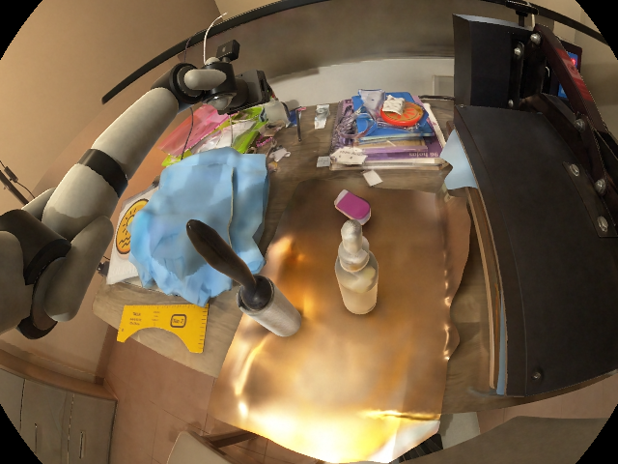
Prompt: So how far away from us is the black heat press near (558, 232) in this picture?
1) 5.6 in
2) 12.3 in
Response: 1)

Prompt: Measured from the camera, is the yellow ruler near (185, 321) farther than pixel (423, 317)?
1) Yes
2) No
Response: 1)

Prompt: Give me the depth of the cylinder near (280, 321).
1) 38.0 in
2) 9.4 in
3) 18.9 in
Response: 2)

